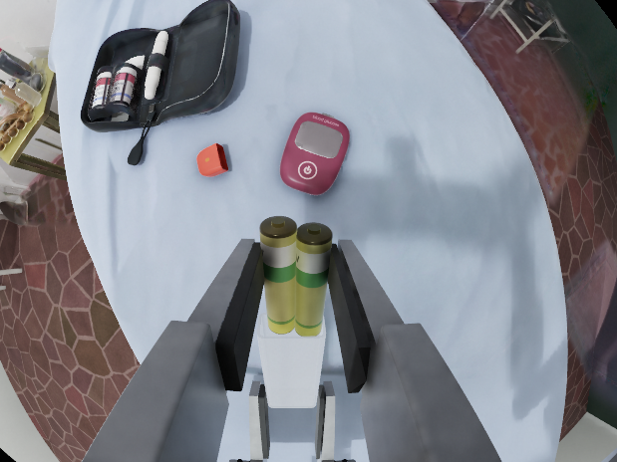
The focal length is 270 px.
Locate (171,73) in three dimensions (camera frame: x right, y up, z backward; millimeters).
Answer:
(-152, 185, -249)

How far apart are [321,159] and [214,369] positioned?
22.1 cm

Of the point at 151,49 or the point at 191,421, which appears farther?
the point at 151,49

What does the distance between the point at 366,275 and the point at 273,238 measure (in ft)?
0.083

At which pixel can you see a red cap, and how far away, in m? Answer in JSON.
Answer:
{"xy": [215, 159], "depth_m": 0.231}

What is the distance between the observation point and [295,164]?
237 mm

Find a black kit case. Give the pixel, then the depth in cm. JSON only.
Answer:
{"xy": [200, 85], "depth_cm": 24.1}

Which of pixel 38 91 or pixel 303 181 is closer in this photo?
pixel 303 181

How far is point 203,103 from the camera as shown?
22.2cm

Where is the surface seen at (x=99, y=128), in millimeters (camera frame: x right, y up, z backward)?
(-230, 120, -226)

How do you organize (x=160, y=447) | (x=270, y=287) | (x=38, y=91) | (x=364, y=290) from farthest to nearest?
(x=38, y=91)
(x=270, y=287)
(x=364, y=290)
(x=160, y=447)

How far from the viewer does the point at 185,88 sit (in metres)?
0.244

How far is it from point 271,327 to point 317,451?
8.2 cm

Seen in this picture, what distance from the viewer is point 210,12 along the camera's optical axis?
23.9 centimetres

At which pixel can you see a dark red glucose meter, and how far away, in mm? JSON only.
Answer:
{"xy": [300, 158], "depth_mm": 237}

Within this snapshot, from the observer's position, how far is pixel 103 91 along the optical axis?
0.708ft

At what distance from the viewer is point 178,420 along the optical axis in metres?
0.022

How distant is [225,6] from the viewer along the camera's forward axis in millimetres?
233

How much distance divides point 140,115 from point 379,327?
0.321 m

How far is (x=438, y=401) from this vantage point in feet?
0.077

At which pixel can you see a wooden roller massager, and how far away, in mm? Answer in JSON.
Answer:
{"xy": [24, 113], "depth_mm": 387}
